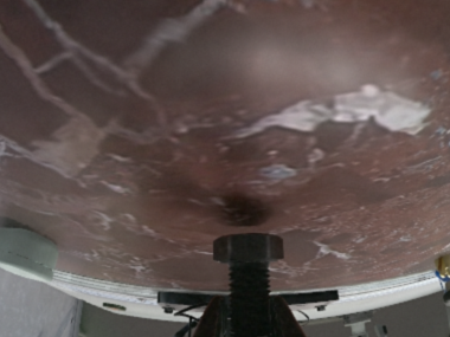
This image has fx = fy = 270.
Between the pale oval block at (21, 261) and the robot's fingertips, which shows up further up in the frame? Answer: the pale oval block at (21, 261)
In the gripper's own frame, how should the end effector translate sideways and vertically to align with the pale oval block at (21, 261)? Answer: 13.5 cm left / 1.6 cm down
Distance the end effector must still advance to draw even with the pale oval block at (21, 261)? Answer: 2.2 cm
